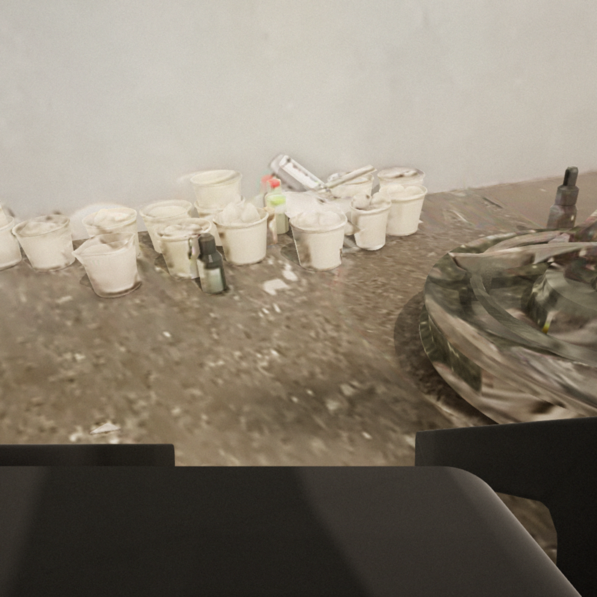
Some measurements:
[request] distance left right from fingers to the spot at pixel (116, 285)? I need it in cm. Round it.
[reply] 18 centimeters to the left to line up with the spot at pixel (116, 285).
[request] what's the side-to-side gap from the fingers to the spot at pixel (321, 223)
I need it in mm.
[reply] For the spot at pixel (321, 223): 24 millimeters to the right.
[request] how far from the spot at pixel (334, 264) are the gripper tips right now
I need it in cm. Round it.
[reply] About 40 centimeters straight-line.
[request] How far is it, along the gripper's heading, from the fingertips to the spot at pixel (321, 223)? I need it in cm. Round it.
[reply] Estimated 38 centimeters.
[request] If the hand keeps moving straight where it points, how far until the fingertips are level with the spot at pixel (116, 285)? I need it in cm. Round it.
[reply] 37 centimeters or so.
